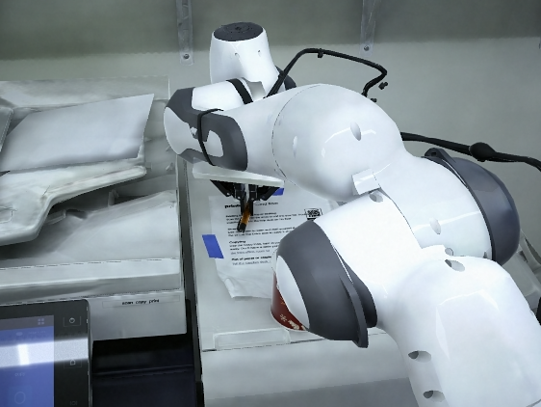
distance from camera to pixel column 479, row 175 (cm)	61
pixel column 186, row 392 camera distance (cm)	110
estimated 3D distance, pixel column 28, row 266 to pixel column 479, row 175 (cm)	67
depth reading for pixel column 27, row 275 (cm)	100
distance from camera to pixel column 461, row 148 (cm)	67
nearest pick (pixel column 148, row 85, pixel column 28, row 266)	pixel column 28, row 266
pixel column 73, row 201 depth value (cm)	119
